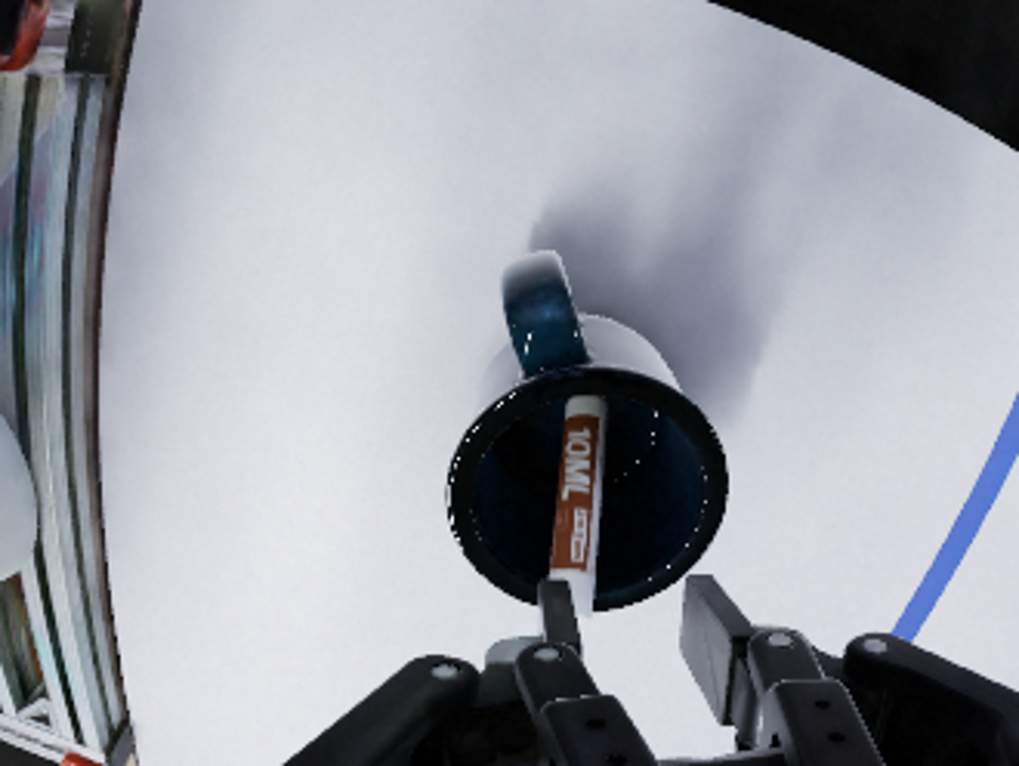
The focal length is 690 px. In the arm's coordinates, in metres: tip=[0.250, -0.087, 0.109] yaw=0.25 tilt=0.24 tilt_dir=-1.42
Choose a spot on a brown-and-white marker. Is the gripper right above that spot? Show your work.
Brown-and-white marker: pixel (591, 449)
Going straight down, the gripper lands at: (585, 424)
Offset right in the picture: about 0.002 m
Offset up in the picture: about -0.008 m
Picture right, in the arm's axes = (cos(yaw), sin(yaw)) = (cos(0.25), sin(0.25)) = (0.969, 0.247)
Picture up, in the arm's axes = (-sin(yaw), cos(yaw)) = (-0.247, 0.969)
Move = offset right * picture right + offset up * picture up = 0.002 * (0.969, 0.247) + (-0.008) * (-0.247, 0.969) = (0.004, -0.007) m
Goal = tip + move = (0.250, -0.087) + (0.004, -0.007) = (0.254, -0.094) m
Length of the move = sqrt(0.004^2 + (-0.007)^2) = 0.008 m
Lined up (within 0.02 m)? 0.008 < 0.02, so yes
